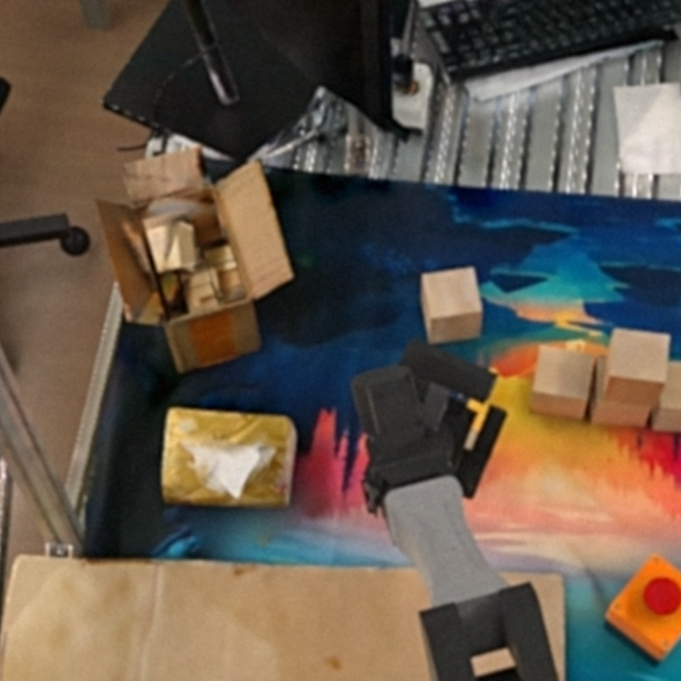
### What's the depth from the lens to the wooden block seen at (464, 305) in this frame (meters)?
Estimated at 1.61 metres.

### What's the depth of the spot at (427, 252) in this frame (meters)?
Estimated at 1.72 metres.

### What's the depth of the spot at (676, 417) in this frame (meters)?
Estimated at 1.57 metres.

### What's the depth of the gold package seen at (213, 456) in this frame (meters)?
Estimated at 1.54 metres.

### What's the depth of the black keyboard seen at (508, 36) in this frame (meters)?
Estimated at 1.83 metres.

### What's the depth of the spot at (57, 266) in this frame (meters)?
Estimated at 2.60 metres.

